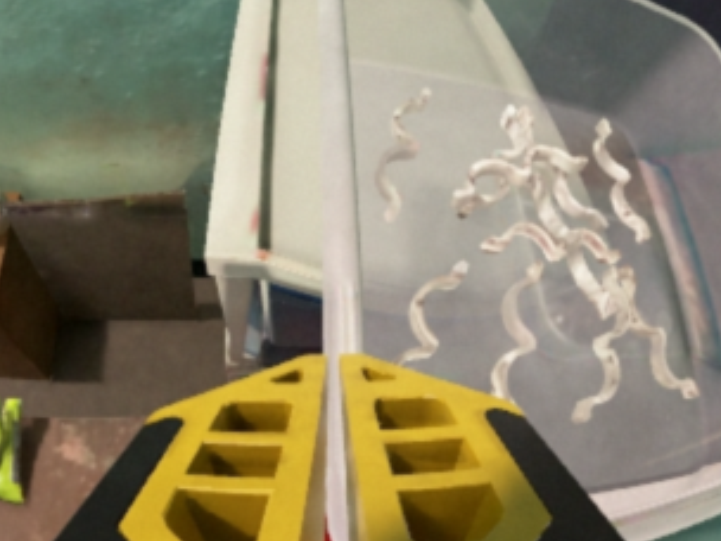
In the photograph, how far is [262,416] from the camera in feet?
0.248

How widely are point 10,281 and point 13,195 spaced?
17.2 centimetres

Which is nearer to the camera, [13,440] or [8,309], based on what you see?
[13,440]

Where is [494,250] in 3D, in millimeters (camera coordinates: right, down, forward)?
(58, -8, 208)

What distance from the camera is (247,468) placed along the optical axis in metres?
0.064

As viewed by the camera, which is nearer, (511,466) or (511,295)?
(511,466)

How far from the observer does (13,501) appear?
311 mm

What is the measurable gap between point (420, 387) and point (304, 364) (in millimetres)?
23

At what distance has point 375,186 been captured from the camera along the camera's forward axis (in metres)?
0.210

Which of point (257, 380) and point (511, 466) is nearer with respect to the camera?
point (511, 466)

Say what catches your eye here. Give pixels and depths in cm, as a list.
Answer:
- wavy white strip (558, 252): 21.0 cm

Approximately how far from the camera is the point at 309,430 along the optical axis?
0.065 meters

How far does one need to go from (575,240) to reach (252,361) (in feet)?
0.893

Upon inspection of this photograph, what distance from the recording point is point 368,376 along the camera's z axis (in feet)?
0.287

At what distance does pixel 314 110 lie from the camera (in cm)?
34.2

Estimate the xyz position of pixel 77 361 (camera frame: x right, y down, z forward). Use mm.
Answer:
(-654, 222, 998)

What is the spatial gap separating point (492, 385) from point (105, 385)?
1.045 metres

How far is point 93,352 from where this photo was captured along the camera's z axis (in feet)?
3.351
